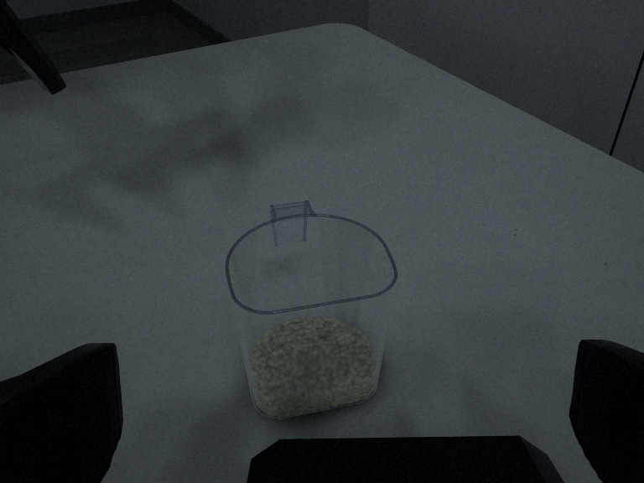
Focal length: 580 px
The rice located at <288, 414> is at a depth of 0.270 m.
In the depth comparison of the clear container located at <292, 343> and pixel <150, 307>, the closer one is the clear container located at <292, 343>.
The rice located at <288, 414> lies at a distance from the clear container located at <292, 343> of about 0.052 m.
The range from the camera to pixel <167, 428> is 0.271 m.
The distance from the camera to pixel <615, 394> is 0.110 m.
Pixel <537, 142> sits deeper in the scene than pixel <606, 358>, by 0.373 m.
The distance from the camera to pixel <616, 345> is 0.117 m.
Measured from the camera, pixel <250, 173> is 0.450 m away.
